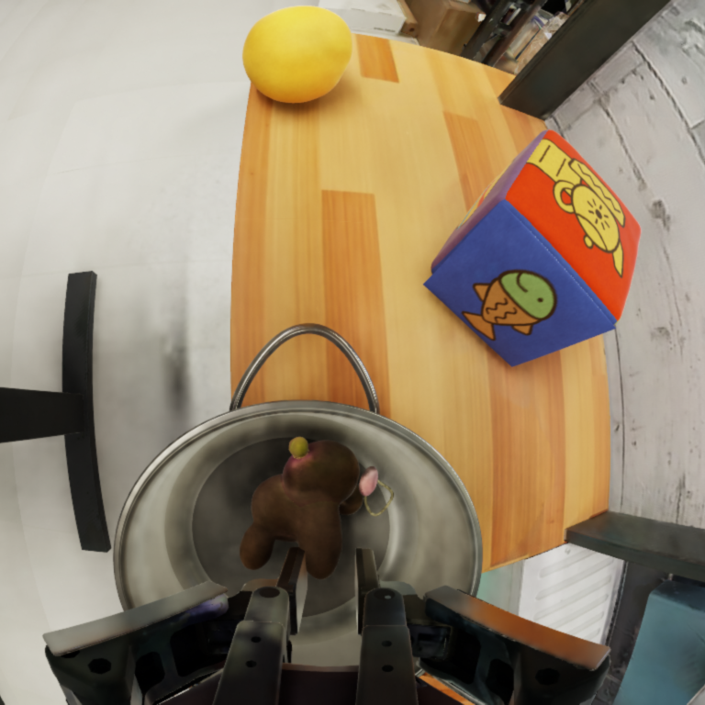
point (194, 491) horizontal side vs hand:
left
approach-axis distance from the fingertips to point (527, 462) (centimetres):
5
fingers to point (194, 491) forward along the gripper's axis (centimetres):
1
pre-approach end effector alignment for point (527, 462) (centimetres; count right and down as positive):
+11, -3
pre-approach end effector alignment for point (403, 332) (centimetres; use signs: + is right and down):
+4, -11
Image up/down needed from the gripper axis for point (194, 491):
up
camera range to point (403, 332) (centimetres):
18
